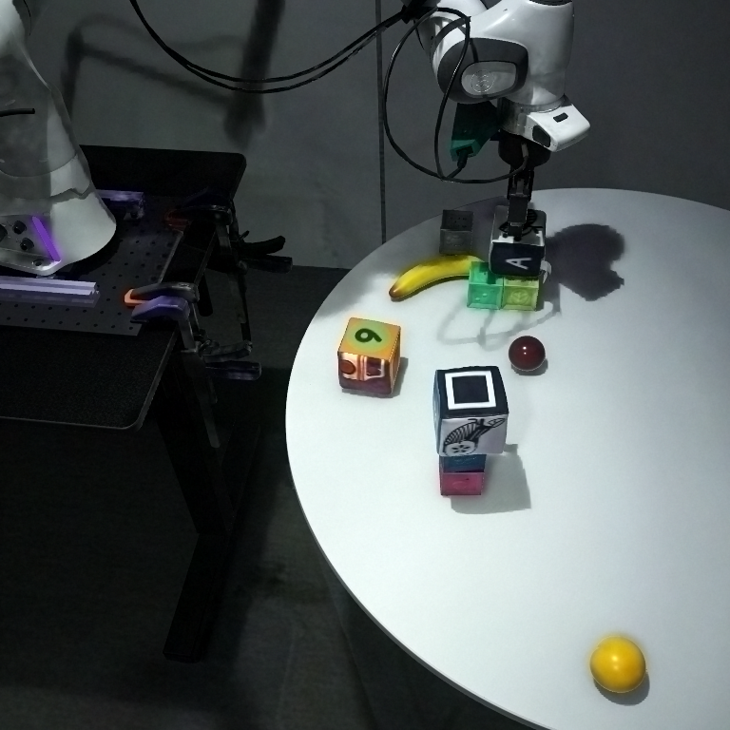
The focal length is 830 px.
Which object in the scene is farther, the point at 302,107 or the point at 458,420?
the point at 302,107

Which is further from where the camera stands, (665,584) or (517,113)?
(517,113)

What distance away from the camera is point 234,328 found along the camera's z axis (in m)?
2.35

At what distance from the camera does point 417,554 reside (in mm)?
1049

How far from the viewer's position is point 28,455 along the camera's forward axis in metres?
2.09

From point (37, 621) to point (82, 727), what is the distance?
0.27 metres

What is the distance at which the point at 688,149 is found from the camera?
6.689 feet

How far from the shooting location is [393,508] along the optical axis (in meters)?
1.10

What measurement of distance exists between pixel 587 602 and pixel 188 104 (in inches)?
65.24

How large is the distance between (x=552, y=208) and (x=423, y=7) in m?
0.55

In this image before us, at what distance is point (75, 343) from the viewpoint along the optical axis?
1129 millimetres

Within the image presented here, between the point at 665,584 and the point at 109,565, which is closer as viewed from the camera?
the point at 665,584

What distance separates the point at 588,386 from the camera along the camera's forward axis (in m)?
1.22

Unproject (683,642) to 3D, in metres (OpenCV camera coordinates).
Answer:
(0.372, 0.323, 0.962)

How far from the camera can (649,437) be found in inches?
45.54

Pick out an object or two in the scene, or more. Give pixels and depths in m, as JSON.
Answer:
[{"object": "light green building block", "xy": [522, 297], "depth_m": 1.311}, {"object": "dark red plum", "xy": [531, 355], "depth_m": 1.212}, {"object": "yellow banana", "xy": [405, 284], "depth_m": 1.343}, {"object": "toy cube block", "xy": [363, 343], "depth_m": 1.185}]

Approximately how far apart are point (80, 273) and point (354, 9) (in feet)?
3.41

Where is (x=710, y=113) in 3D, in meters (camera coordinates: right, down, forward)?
(0.821, -0.597, 1.960)
